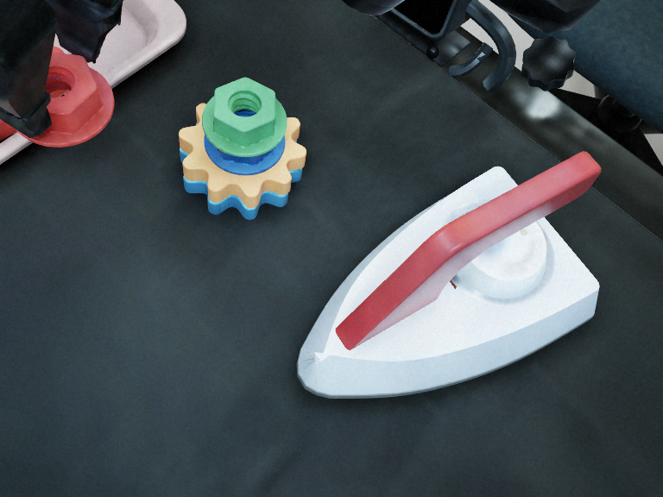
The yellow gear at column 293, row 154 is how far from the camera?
About 30.7 cm

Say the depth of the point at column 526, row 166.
About 34.4 cm

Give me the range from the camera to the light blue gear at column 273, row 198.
About 31.2 cm

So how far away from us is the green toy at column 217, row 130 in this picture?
About 28.5 cm

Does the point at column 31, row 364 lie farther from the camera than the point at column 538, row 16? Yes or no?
Yes

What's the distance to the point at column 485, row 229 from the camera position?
About 23.8 cm

